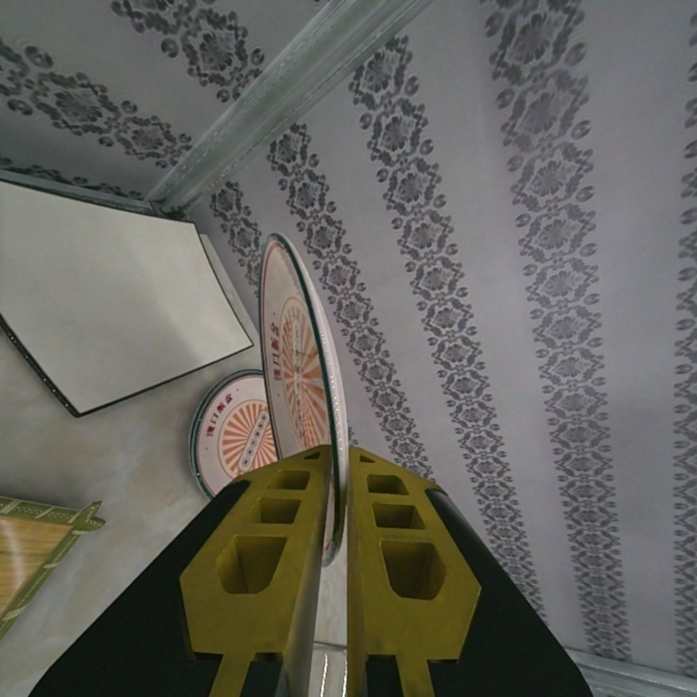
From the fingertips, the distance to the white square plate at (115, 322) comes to 11.8 in.
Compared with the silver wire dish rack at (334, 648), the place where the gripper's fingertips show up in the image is higher.
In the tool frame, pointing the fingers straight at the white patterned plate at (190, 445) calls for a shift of 7.3 in to the left and 4.7 in down.
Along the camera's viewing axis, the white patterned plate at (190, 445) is 9.8 in out.
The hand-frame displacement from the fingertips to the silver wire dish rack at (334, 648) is 0.7 in to the left, 16.0 in down and 2.5 in forward.
